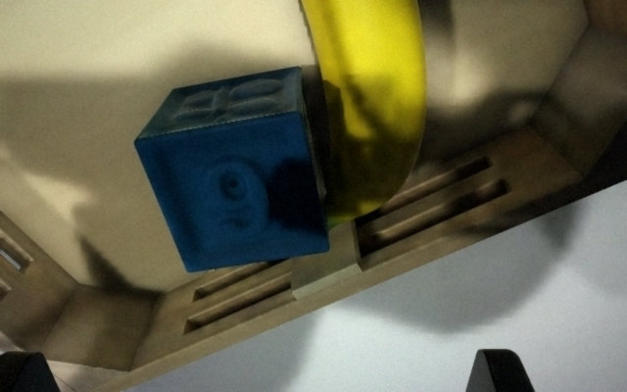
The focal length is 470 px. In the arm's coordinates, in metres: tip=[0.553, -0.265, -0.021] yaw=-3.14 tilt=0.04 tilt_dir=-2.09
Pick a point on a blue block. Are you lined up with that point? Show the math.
Blue block: at (222, 171)
Spot straight below the gripper: (281, 191)
Error right in the image ~ -0.019 m
Error up in the image ~ 0.009 m
Image right, in the arm's axes = (cos(yaw), sin(yaw)) = (cos(-3.14), sin(-3.14)) = (-1.000, -0.002)
Image up, in the arm's axes = (-sin(yaw), cos(yaw)) = (0.002, -1.000)
Move = error right * image right + error up * image up = -0.019 * (-1.000, -0.002) + 0.009 * (0.002, -1.000) = (0.019, -0.009) m
New position = tip + move = (0.553, -0.265) + (0.019, -0.009) = (0.572, -0.274) m
Distance to move = sqrt(0.019**2 + (-0.009)**2) = 0.021 m
Lined up (within 0.02 m)? 0.021 >= 0.02, so no
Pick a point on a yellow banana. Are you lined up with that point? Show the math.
Yellow banana: at (372, 140)
Spot straight below the gripper: (281, 191)
Error right in the image ~ 0.032 m
Error up in the image ~ 0.013 m
Image right, in the arm's axes = (cos(yaw), sin(yaw)) = (cos(-3.14), sin(-3.14)) = (-1.000, -0.002)
Image up, in the arm's axes = (-sin(yaw), cos(yaw)) = (0.002, -1.000)
Move = error right * image right + error up * image up = 0.032 * (-1.000, -0.002) + 0.013 * (0.002, -1.000) = (-0.032, -0.013) m
New position = tip + move = (0.553, -0.265) + (-0.032, -0.013) = (0.521, -0.278) m
Distance to move = sqrt((-0.032)**2 + (-0.013)**2) = 0.035 m
Lined up (within 0.02 m)? 0.035 >= 0.02, so no
